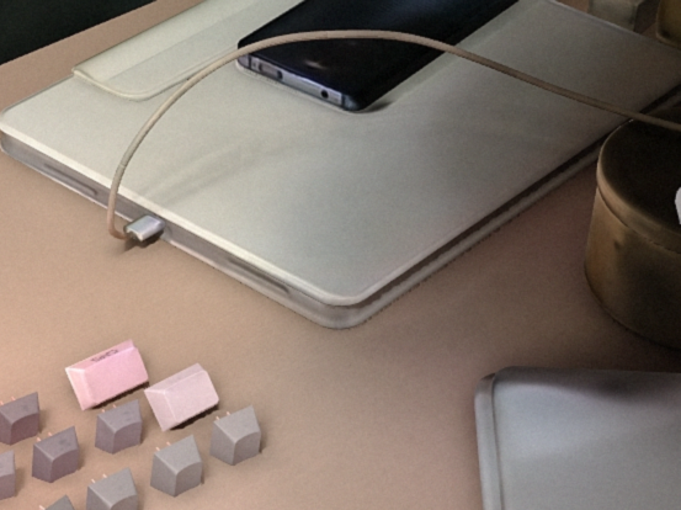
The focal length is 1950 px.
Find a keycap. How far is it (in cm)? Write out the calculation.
Pixel: (238, 446)
Edge pixels: (227, 411), (240, 461)
Size in the image = √((240 - 227)² + (461 - 411)²) = 52 px
Real size ≈ 2.0 cm
Depth = focal length × real size / size in the image = 1950 × 2.0 / 52 = 75.0 cm
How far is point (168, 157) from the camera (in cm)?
89.7
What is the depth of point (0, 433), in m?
0.756
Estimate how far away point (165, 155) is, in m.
0.898
